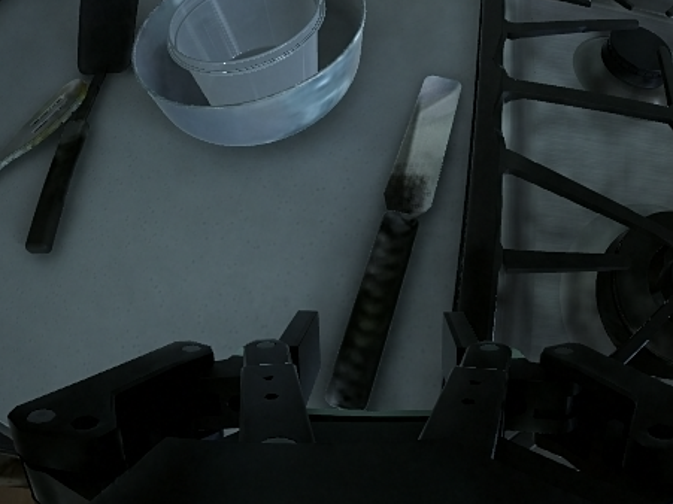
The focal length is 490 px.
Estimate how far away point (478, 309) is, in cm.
24.5
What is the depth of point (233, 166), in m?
0.342
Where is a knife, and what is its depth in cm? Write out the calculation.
Location: (381, 291)
Edge pixels: (374, 237), (413, 249)
Apparent span = √((413 - 374)² + (249 - 237)²) = 41 px
Physical span ≈ 2.4 cm
Depth = focal length × physical span / apparent span = 490 × 2.4 / 41 = 28.7 cm
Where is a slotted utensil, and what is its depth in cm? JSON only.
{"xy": [41, 127], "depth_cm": 35.2}
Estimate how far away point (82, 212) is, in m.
0.321
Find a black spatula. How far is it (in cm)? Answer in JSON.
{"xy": [97, 57], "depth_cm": 39.7}
